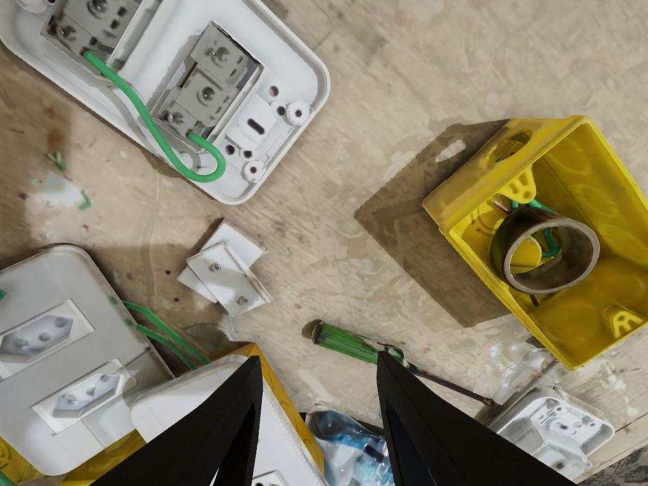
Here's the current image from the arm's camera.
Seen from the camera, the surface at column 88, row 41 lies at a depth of 11.9 cm.
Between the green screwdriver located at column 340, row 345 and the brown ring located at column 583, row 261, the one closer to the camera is the brown ring.
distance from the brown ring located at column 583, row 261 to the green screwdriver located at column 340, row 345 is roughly 13.5 cm
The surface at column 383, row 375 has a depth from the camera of 10.1 cm.
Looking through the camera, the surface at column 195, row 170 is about 16.5 cm away.
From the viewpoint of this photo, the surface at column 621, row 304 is 16.5 cm away.
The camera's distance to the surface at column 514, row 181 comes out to 12.7 cm.
